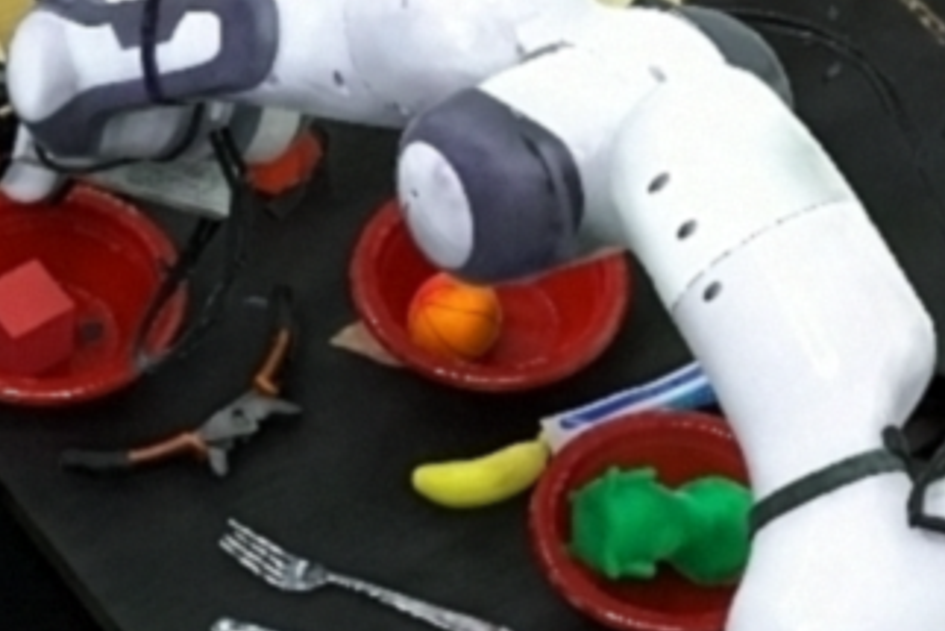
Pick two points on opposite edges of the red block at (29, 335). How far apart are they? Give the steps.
Physical size ≈ 6.7 cm
Edges: (0, 276), (46, 369)
Size in the image = √((46 − 0)² + (369 − 276)²) = 104 px
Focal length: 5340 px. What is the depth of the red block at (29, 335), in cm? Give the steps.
Distance from the camera = focal length × physical size ÷ size in the image = 5340 × 6.7 ÷ 104 = 344.0 cm
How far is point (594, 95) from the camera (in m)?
2.720
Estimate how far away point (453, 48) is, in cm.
277.8
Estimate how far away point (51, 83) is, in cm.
300.8
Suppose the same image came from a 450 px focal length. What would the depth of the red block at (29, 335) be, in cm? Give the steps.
Distance from the camera = focal length × physical size ÷ size in the image = 450 × 6.7 ÷ 104 = 29.0 cm
